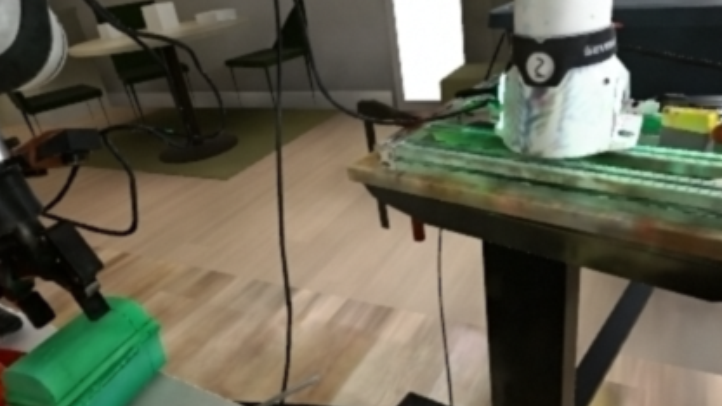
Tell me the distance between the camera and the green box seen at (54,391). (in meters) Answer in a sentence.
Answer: Seen from the camera, the green box seen at (54,391) lies at a depth of 0.508 m.
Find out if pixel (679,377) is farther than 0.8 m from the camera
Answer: Yes.
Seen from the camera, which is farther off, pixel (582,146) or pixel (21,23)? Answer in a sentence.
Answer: Of pixel (582,146) and pixel (21,23), the one farther from the camera is pixel (582,146).
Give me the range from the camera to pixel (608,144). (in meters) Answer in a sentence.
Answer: The distance between the lens and pixel (608,144) is 0.615 m.
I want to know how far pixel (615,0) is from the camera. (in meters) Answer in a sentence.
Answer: From the lens, pixel (615,0) is about 0.872 m away.
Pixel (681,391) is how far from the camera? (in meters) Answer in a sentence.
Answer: The camera's distance to pixel (681,391) comes out to 1.178 m.
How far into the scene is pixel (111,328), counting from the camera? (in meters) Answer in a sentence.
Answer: Pixel (111,328) lies at roughly 0.572 m from the camera.
